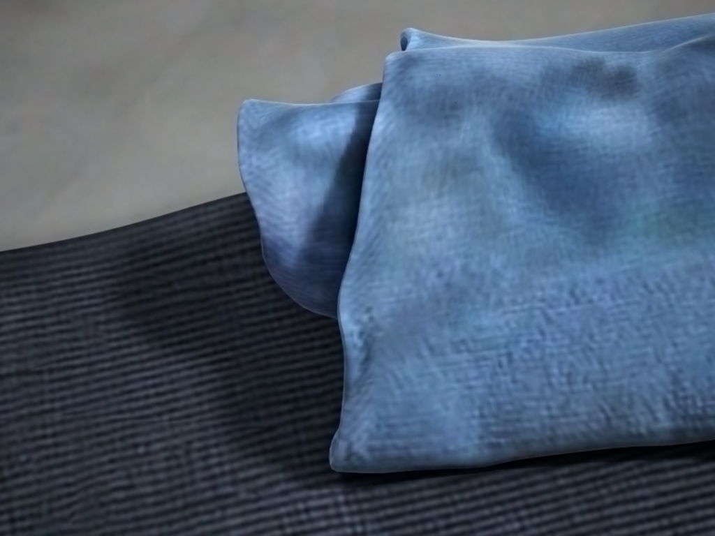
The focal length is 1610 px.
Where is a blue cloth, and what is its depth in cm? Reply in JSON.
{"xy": [574, 197], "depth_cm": 33.4}
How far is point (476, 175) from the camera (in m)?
0.33
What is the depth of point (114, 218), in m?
0.42
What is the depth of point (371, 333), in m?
0.32
